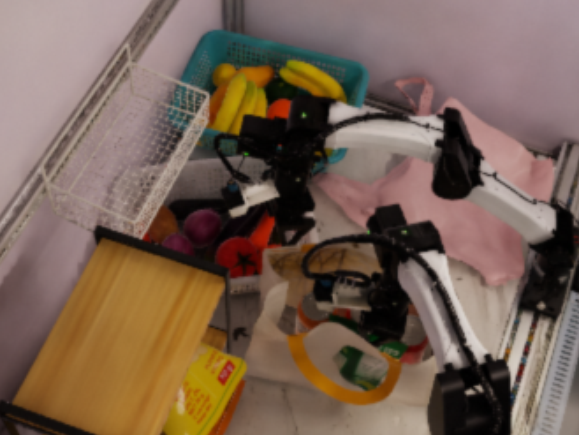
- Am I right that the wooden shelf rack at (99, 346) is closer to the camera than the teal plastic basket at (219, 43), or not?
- Yes.
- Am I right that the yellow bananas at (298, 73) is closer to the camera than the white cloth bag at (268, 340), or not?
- No.
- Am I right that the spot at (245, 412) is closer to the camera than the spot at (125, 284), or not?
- No.
